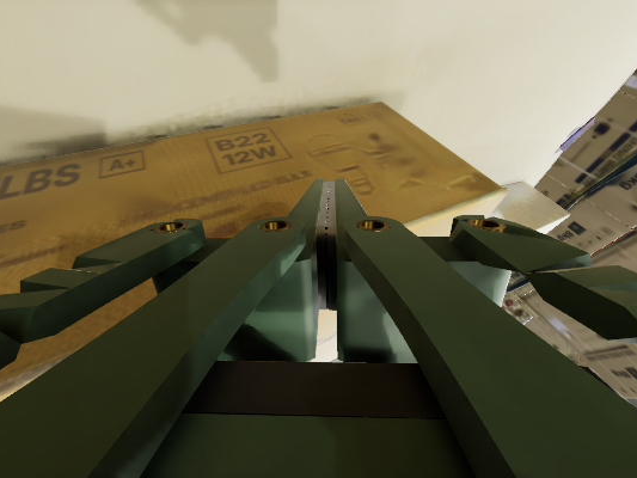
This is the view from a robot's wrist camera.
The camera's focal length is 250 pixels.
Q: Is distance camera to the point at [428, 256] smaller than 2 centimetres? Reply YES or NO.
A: NO
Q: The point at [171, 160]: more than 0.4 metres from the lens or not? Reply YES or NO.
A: NO
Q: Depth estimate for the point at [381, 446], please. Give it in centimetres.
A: Looks like 1.8 centimetres.
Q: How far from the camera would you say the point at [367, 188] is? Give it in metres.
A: It's roughly 0.180 metres from the lens.
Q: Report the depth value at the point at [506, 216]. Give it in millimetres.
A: Close to 547 millimetres.
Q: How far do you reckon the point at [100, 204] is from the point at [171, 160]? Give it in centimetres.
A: Somewhere around 5.4 centimetres.
